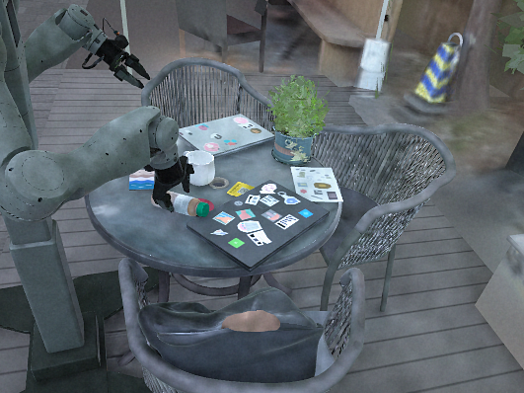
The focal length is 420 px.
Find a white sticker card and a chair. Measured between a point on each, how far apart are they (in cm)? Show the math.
White sticker card: pixel (321, 186), depth ~ 143.7 cm
Chair: pixel (365, 227), depth ~ 142.2 cm
Offset across the image ~ 20.4 cm
Depth offset = 143.7 - 142.2 = 1.5 cm
Total distance = sqrt(offset across the image**2 + depth offset**2) = sqrt(20.4**2 + 1.5**2) = 20.5 cm
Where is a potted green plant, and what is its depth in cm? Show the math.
Pixel: (293, 107)
Edge pixels: (273, 122), (324, 117)
Size in pixels = sqrt((324 - 273)**2 + (122 - 117)**2) = 51 px
Physical size ~ 18.0 cm
Distance from the camera = focal length * physical size / size in pixels = 420 * 18.0 / 51 = 148.2 cm
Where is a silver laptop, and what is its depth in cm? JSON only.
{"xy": [228, 134], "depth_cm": 159.4}
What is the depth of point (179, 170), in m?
1.071
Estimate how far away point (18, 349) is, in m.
1.635
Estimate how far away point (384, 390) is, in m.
1.682
